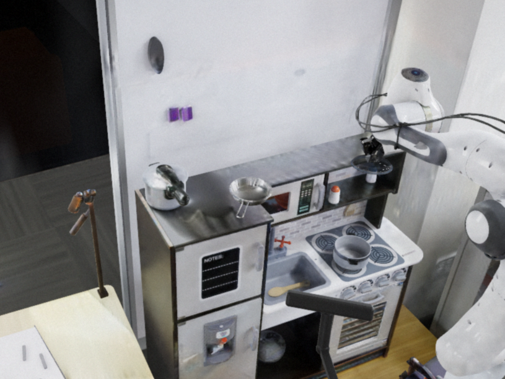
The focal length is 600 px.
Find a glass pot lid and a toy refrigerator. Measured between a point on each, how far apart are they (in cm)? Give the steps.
Glass pot lid: pixel (373, 169), depth: about 178.2 cm
Toy refrigerator: pixel (236, 267), depth: about 175.1 cm
Offset in the image plane: about 49.9 cm
Depth offset = 178.2 - 175.1 = 3.1 cm
Distance = sqrt(offset in the image plane^2 + depth offset^2) = sqrt(49.9^2 + 3.1^2) = 50.0 cm
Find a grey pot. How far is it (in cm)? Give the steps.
Position in the image: (344, 254)
Opposite edges: (334, 247), (369, 255)
Apparent size = sqrt((369 - 334)^2 + (255 - 247)^2) = 36 px
Physical size: about 12.1 cm
Distance = focal length * physical size / apparent size = 600 * 12.1 / 36 = 201.7 cm
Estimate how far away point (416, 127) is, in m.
1.49
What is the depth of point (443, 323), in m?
2.58
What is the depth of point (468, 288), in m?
2.39
